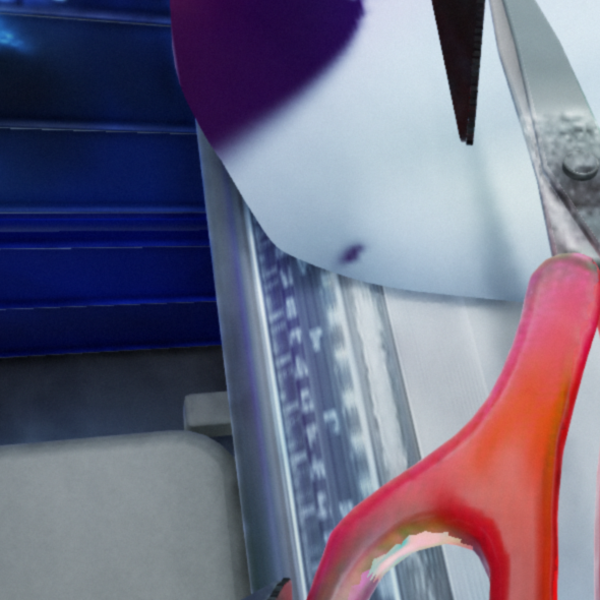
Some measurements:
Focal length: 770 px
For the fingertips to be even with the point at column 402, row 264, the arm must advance 117 mm.
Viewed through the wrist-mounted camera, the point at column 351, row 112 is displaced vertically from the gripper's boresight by 101 mm up.
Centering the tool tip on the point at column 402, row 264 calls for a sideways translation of 12 mm left.
